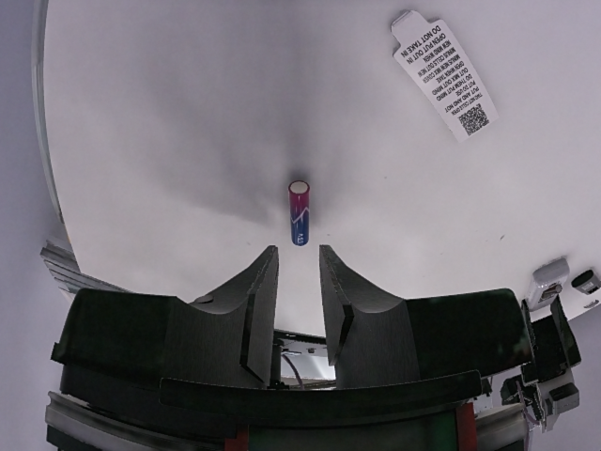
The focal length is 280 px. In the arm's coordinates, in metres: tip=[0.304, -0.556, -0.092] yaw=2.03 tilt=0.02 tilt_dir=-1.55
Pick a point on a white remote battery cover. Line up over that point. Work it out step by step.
White remote battery cover: at (439, 67)
Spot straight below the gripper: (299, 228)
Error right in the picture ≈ 0.052 m
Error up in the picture ≈ 0.088 m
Picture right, in the arm's axes = (cos(yaw), sin(yaw)) = (cos(2.03), sin(2.03)) = (-0.443, 0.896)
Picture up, in the arm's axes = (-sin(yaw), cos(yaw)) = (-0.896, -0.443)
Move = error right × picture right + error up × picture up = 0.052 × (-0.443, 0.896) + 0.088 × (-0.896, -0.443) = (-0.102, 0.008) m
Target = tip + move = (0.304, -0.556) + (-0.102, 0.008) = (0.202, -0.548) m
Length of the move = √((-0.102)² + 0.008²) = 0.102 m
Lined up to begin with (within 0.02 m)? 0.102 ≥ 0.02, so no
